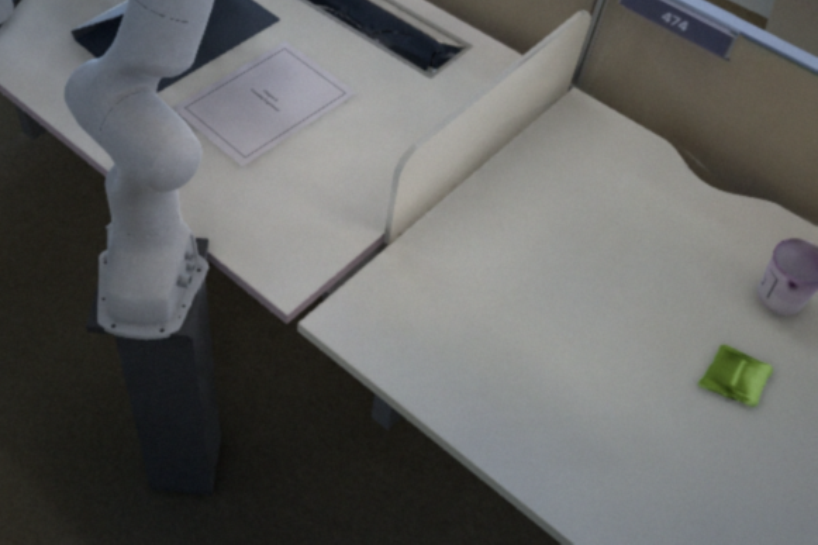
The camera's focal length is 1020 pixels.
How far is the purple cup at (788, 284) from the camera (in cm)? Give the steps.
Actual size ≈ 12.6 cm
Endpoints: (776, 312), (808, 241)
Apparent size = √((808 - 776)² + (312 - 241)²) = 78 px
Depth = focal length · actual size / apparent size = 1020 · 12.6 / 78 = 164.8 cm
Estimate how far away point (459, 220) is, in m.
1.811
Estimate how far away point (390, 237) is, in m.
1.795
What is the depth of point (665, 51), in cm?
186.6
